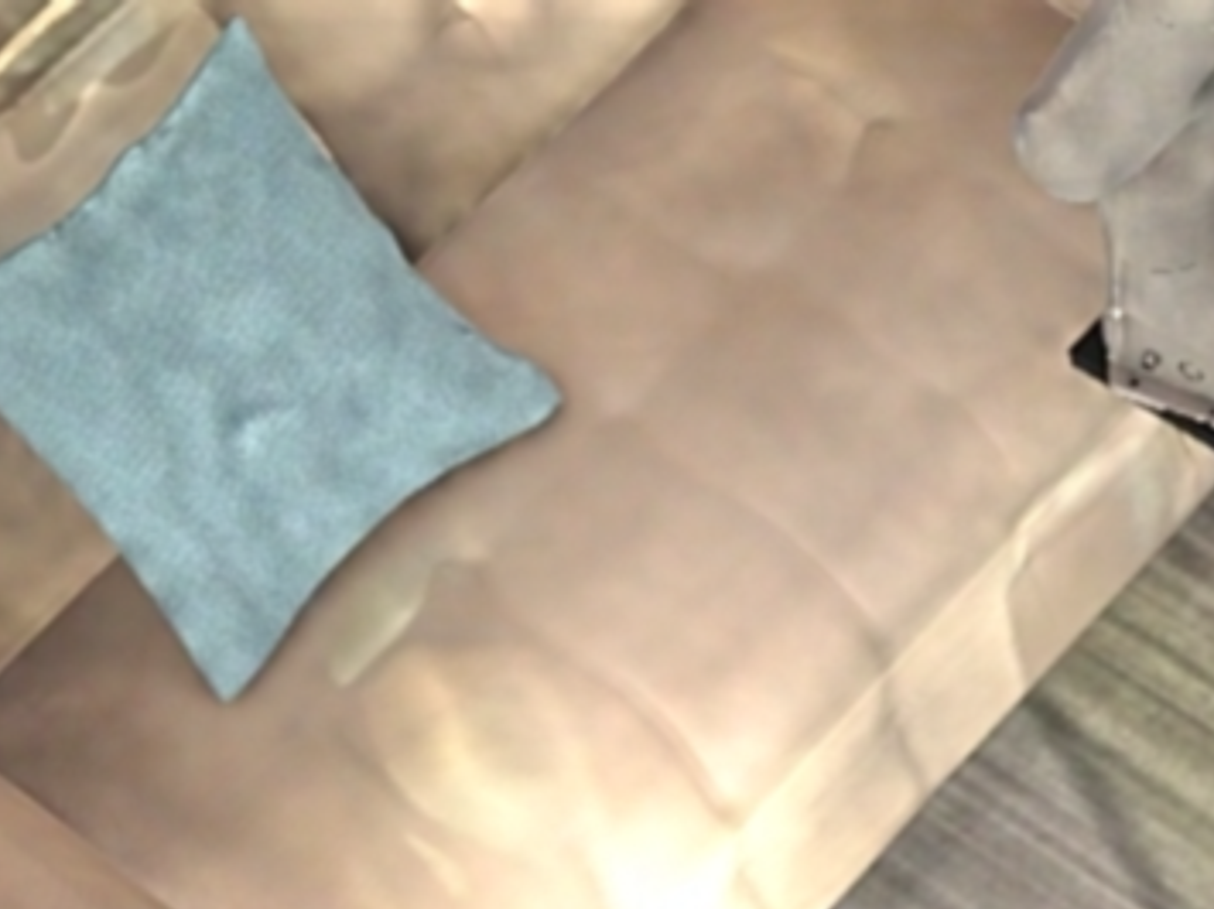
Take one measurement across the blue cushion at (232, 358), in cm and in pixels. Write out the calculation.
Real size ~ 37.2 cm
Edge pixels: (89, 191), (374, 525)
Size in the image = sqrt((374 - 89)**2 + (525 - 191)**2) = 439 px
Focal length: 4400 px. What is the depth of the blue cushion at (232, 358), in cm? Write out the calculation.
Distance from the camera = focal length * real size / size in the image = 4400 * 37.2 / 439 = 372.8 cm
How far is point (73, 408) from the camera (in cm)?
370.3
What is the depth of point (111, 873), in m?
3.64
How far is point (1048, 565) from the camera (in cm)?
401.1
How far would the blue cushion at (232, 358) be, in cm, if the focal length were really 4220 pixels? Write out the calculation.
Distance from the camera = focal length * real size / size in the image = 4220 * 37.2 / 439 = 357.6 cm
